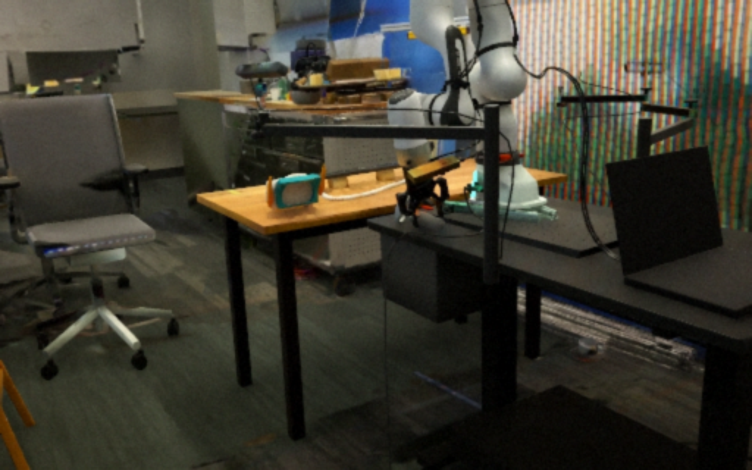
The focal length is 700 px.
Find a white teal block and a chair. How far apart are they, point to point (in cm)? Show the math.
White teal block: at (297, 196), depth: about 214.1 cm
Chair: at (59, 203), depth: about 305.6 cm
Gap in the image plane: about 113.5 cm
Depth gap = 305.6 - 214.1 = 91.5 cm
Distance = sqrt(gap in the image plane^2 + depth gap^2) = sqrt(113.5^2 + 91.5^2) = 145.8 cm
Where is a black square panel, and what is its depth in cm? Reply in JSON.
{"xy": [683, 218], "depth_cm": 151.9}
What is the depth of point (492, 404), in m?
2.096
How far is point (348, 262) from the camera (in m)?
3.492
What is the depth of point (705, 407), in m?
1.486
